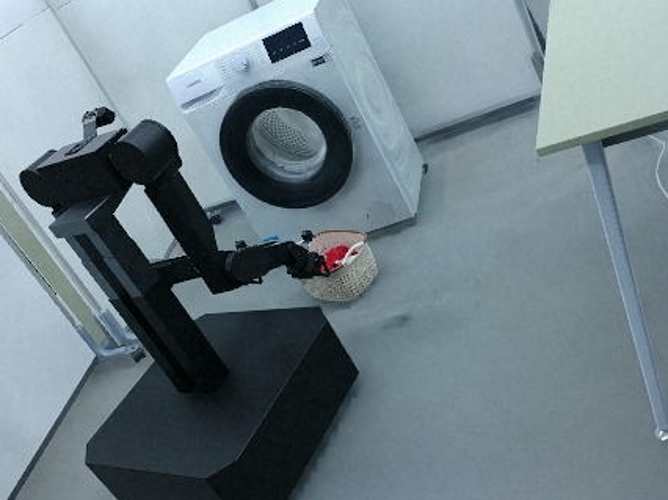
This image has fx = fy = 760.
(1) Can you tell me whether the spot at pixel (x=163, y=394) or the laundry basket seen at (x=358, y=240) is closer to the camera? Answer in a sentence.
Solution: Weighing the spot at pixel (x=163, y=394) against the laundry basket seen at (x=358, y=240) for camera distance, the nearer is the spot at pixel (x=163, y=394).
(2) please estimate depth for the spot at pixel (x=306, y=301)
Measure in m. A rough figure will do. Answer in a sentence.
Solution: In camera coordinates, the spot at pixel (x=306, y=301) has a depth of 2.7 m.
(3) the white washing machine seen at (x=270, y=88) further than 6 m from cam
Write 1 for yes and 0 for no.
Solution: 0
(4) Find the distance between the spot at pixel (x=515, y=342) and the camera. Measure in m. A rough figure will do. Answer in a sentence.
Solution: The depth at the spot at pixel (x=515, y=342) is 2.0 m.
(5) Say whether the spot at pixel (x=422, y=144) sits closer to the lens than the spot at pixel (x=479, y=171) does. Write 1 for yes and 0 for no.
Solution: 0
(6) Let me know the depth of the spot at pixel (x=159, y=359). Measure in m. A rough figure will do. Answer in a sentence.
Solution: The depth at the spot at pixel (x=159, y=359) is 2.1 m.
